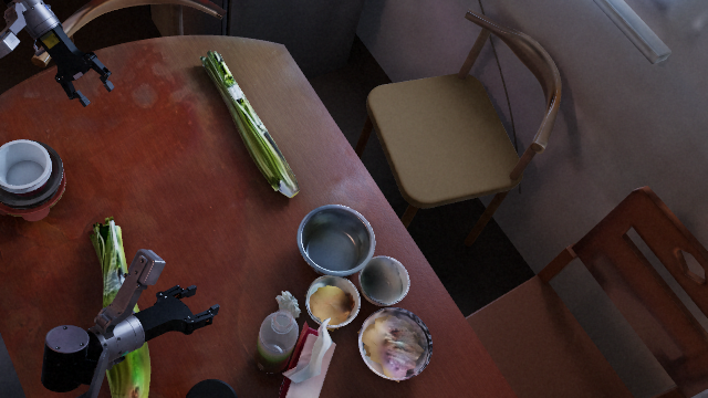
distance between the chair at (419, 131) and the steel bowl at (342, 247) - 0.7 metres.
camera-to-red tissue pack at (309, 380) distance - 1.3 metres.
